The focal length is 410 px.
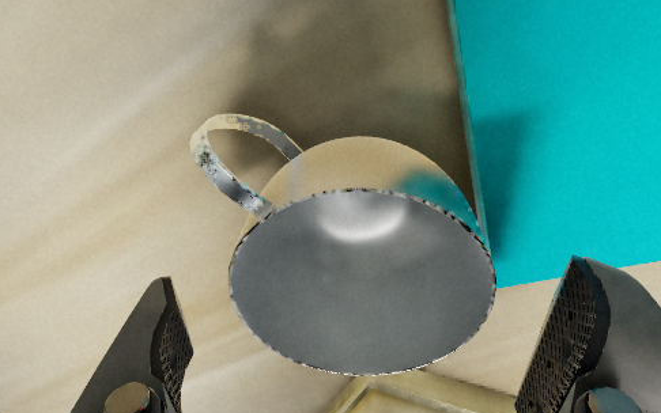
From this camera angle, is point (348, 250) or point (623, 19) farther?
point (348, 250)

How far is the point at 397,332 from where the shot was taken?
155 mm

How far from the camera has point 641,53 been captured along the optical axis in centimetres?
11.4

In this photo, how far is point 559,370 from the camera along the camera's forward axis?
0.095 metres

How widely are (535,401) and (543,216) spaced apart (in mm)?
66

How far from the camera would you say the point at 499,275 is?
0.535 feet

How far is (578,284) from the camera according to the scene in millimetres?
88

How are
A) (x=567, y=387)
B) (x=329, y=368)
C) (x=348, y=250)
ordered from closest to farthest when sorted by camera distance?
(x=567, y=387) → (x=329, y=368) → (x=348, y=250)

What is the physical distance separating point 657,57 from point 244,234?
12.7cm

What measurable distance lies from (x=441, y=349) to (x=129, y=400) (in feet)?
0.322

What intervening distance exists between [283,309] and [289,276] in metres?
0.015

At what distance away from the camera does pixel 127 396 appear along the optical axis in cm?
7.8

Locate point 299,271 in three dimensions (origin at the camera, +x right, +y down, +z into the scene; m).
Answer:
(-0.013, 0.027, 0.170)

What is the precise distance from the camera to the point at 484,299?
4.91 inches

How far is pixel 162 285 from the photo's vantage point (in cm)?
11.4

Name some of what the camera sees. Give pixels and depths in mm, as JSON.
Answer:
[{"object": "shiny metal container", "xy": [410, 264], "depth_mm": 171}]

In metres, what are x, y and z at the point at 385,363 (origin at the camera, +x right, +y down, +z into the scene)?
(0.020, 0.057, 0.147)

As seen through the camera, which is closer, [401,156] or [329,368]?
[401,156]
